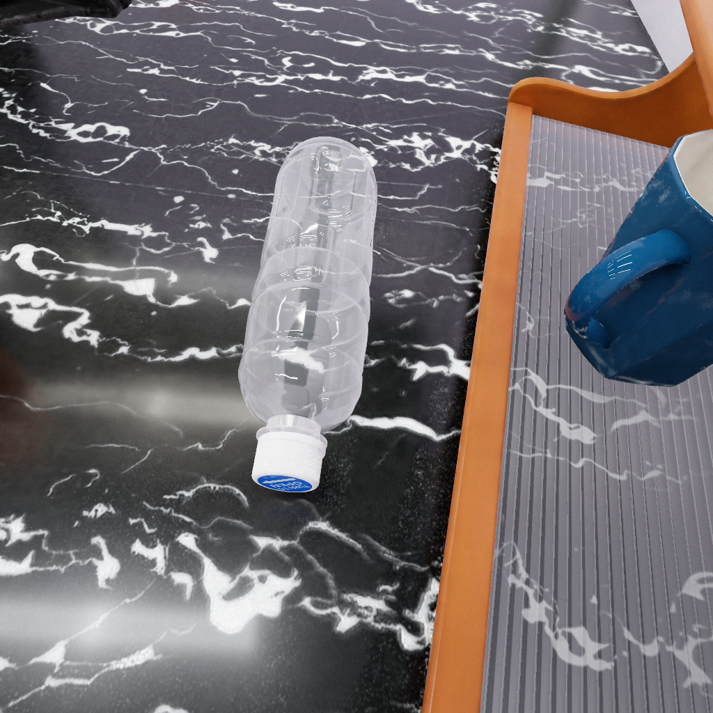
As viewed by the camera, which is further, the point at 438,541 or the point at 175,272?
the point at 175,272

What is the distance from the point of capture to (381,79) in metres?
0.447

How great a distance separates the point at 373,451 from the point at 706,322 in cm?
16.2

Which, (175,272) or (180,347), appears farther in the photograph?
(175,272)

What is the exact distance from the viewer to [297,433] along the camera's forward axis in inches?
8.22

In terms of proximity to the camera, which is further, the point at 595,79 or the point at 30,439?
the point at 595,79

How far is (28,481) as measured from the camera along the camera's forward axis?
227mm

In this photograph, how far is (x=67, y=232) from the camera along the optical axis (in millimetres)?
311

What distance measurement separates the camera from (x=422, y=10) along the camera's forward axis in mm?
531

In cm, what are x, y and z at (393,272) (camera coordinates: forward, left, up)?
(32.2, -2.5, 5.6)

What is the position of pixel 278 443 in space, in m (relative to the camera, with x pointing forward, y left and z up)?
(0.207, 0.034, -0.038)

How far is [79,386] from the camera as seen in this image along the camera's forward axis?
255 millimetres

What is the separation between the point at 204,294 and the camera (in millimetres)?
296

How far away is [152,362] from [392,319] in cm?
14.3

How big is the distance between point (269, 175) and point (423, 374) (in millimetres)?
197

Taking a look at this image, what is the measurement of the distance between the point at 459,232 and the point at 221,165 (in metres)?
0.185

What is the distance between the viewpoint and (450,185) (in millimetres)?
376

